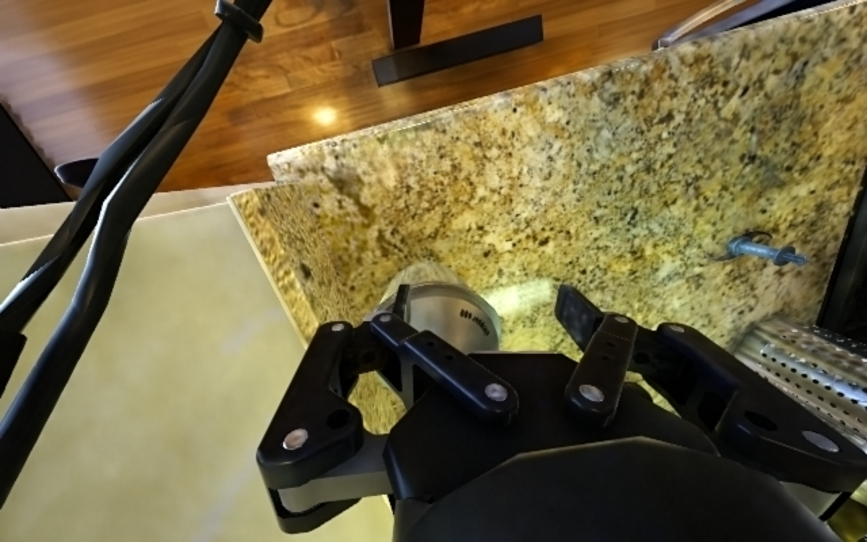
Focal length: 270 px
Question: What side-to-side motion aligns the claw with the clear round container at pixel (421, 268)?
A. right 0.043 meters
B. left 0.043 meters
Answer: B

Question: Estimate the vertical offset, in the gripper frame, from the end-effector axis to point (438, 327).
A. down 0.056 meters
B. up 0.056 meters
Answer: A

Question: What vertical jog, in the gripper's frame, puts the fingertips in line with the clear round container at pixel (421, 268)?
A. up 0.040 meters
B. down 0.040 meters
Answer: B

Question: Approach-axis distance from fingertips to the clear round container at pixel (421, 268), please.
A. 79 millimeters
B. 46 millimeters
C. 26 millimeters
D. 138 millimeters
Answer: D

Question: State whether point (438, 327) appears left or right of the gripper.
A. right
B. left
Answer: B

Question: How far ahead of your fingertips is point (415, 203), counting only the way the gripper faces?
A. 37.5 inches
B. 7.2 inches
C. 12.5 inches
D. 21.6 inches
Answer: B

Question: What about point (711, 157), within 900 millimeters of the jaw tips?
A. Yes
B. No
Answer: A

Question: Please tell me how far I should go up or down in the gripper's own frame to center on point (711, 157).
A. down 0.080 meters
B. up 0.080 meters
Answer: B

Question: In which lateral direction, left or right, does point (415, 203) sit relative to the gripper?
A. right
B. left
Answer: B

